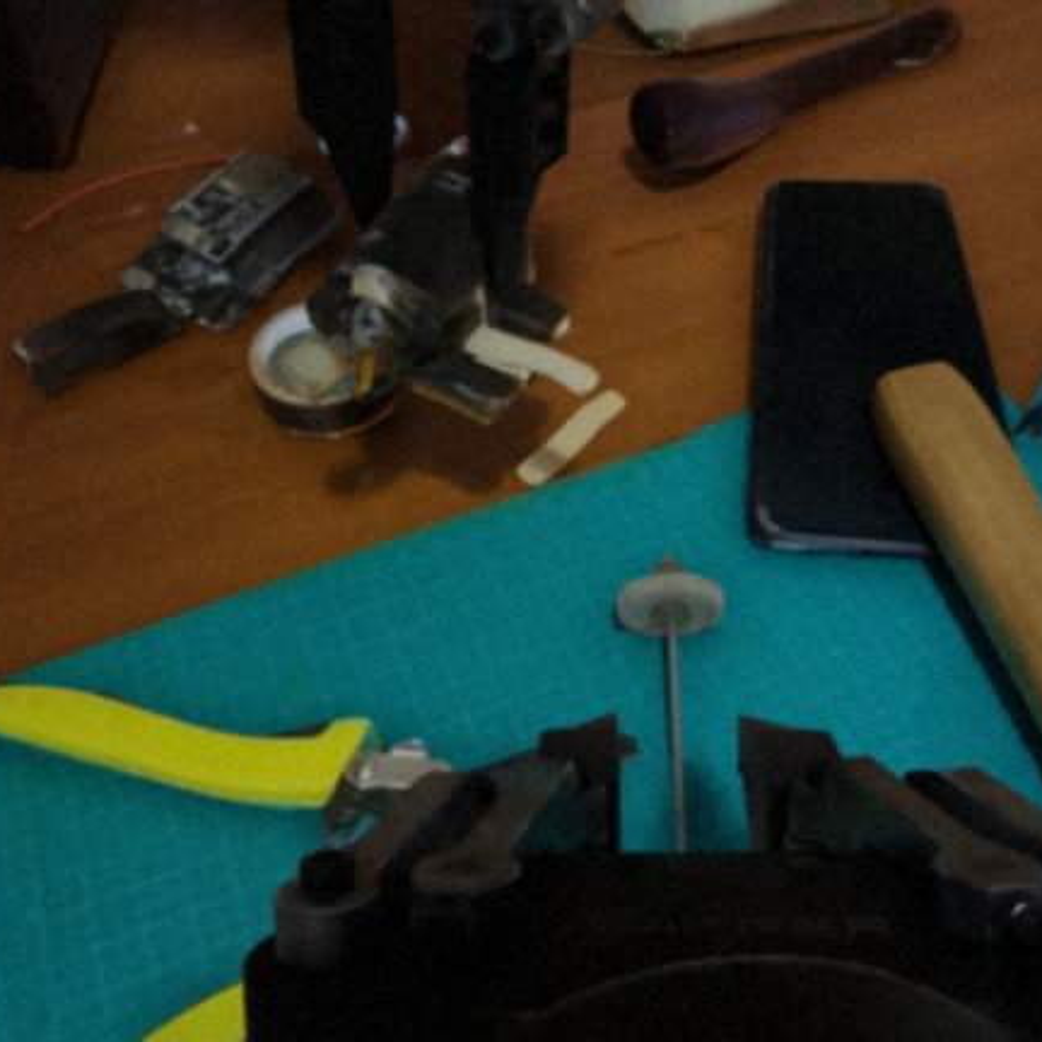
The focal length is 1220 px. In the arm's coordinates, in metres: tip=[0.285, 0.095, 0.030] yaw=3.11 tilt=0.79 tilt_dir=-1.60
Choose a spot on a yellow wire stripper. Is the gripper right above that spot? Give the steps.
Yellow wire stripper: pixel (61, 715)
Spot straight below the gripper: (667, 847)
Error right in the picture: about -0.142 m
Error up in the picture: about 0.030 m
Picture right, in the arm's axes = (cos(yaw), sin(yaw)) = (cos(3.11), sin(3.11)) = (-1.000, 0.032)
Picture up, in the arm's axes = (-sin(yaw), cos(yaw)) = (-0.032, -1.000)
Move = error right * picture right + error up * picture up = -0.142 * (-1.000, 0.032) + 0.030 * (-0.032, -1.000) = (0.141, -0.035) m
Target = tip + move = (0.285, 0.095) + (0.141, -0.035) = (0.426, 0.060) m
Length of the move = sqrt(0.141^2 + (-0.035)^2) = 0.145 m
Lined up (within 0.02 m)? 0.145 >= 0.02, so no
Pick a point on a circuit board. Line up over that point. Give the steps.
Circuit board: pixel (208, 285)
Spot straight below the gripper: (667, 847)
Error right in the picture: about -0.140 m
Error up in the picture: about 0.188 m
Picture right, in the arm's axes = (cos(yaw), sin(yaw)) = (cos(3.11), sin(3.11)) = (-1.000, 0.032)
Picture up, in the arm's axes = (-sin(yaw), cos(yaw)) = (-0.032, -1.000)
Move = error right * picture right + error up * picture up = -0.140 * (-1.000, 0.032) + 0.188 * (-0.032, -1.000) = (0.134, -0.192) m
Target = tip + move = (0.285, 0.095) + (0.134, -0.192) = (0.419, -0.097) m
Length of the move = sqrt(0.134^2 + (-0.192)^2) = 0.234 m
Lined up to begin with (within 0.02 m)? 0.234 >= 0.02, so no
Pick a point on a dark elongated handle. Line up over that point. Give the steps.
Dark elongated handle: pixel (712, 114)
Spot straight below the gripper: (667, 847)
Error right in the picture: about 0.022 m
Error up in the picture: about 0.247 m
Picture right, in the arm's axes = (cos(yaw), sin(yaw)) = (cos(3.11), sin(3.11)) = (-1.000, 0.032)
Picture up, in the arm's axes = (-sin(yaw), cos(yaw)) = (-0.032, -1.000)
Move = error right * picture right + error up * picture up = 0.022 * (-1.000, 0.032) + 0.247 * (-0.032, -1.000) = (-0.030, -0.246) m
Target = tip + move = (0.285, 0.095) + (-0.030, -0.246) = (0.255, -0.151) m
Length of the move = sqrt((-0.030)^2 + (-0.246)^2) = 0.248 m
Lined up to begin with (within 0.02 m)? 0.248 >= 0.02, so no
